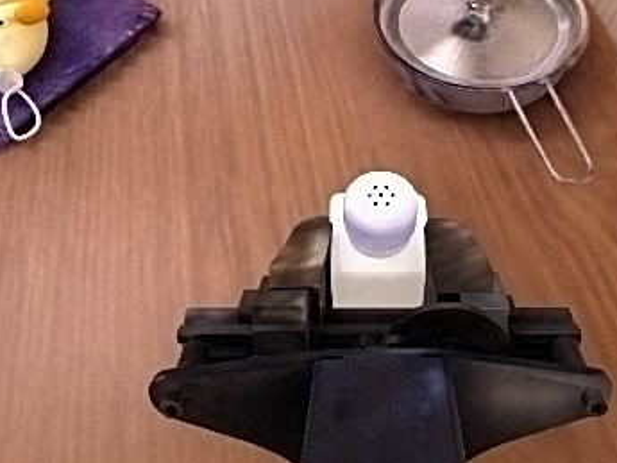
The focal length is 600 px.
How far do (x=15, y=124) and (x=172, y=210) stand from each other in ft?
0.291

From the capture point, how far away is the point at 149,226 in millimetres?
269

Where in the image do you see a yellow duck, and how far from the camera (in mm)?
(6, 27), 289 mm

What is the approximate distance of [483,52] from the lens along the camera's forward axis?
10.78 inches

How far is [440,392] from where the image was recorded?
0.118 m

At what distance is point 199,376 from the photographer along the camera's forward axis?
0.136 meters

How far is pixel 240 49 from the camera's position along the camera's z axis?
0.321 meters

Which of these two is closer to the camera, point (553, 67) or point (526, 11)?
point (553, 67)

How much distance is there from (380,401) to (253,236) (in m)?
0.151

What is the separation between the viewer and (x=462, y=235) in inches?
6.71

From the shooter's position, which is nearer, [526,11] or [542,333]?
[542,333]

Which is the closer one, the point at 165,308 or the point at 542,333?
the point at 542,333

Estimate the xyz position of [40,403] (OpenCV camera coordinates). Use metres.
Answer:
(-0.095, 0.061, 0.235)

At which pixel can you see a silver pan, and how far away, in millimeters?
(494, 97), 264 millimeters

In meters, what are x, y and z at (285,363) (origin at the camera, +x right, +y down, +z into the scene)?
(-0.004, 0.028, 0.133)

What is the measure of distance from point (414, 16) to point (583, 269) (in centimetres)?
14.8

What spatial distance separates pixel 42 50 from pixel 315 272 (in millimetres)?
223

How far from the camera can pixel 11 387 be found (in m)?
0.240

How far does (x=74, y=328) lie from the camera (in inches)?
9.80
